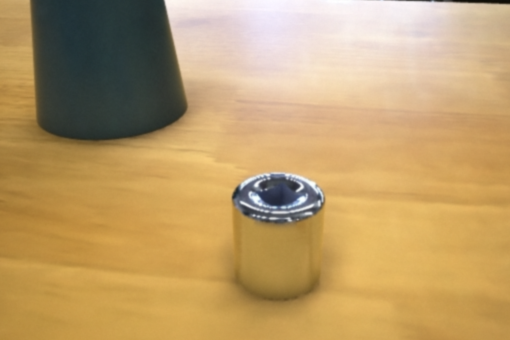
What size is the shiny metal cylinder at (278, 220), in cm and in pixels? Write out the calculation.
Real size ≈ 3.7 cm
Endpoints: (278, 173), (278, 298)
Apparent size = 298 − 173 = 125 px
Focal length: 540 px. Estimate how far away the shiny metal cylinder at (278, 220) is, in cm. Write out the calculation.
Distance = focal length × real size ÷ apparent size = 540 × 3.7 ÷ 125 = 16.0 cm
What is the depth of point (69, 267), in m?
0.17
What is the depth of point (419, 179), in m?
0.22
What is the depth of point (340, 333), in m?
0.15
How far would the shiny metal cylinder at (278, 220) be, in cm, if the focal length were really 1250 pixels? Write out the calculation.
Distance = focal length × real size ÷ apparent size = 1250 × 3.7 ÷ 125 = 37.0 cm
